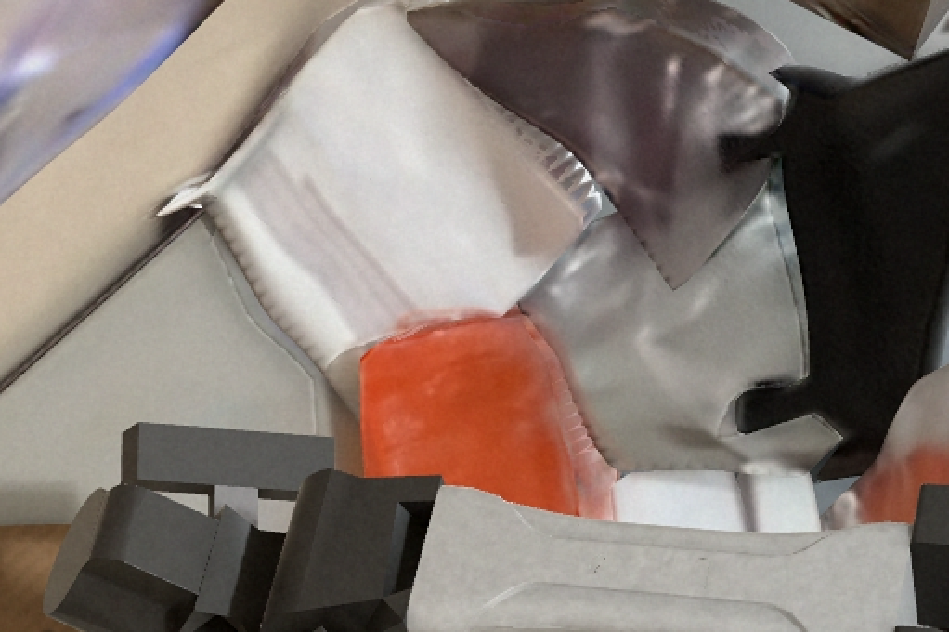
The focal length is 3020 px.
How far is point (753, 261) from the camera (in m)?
1.581
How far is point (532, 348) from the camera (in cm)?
155.0
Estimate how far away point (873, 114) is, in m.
1.620
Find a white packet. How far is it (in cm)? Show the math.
Location: (420, 201)
Edges: (269, 317), (493, 100)
Apparent size = √((493 - 269)² + (317 - 100)²) = 312 px
Actual size ≈ 16.2 cm
Distance = focal length × actual size / apparent size = 3020 × 16.2 / 312 = 156.8 cm
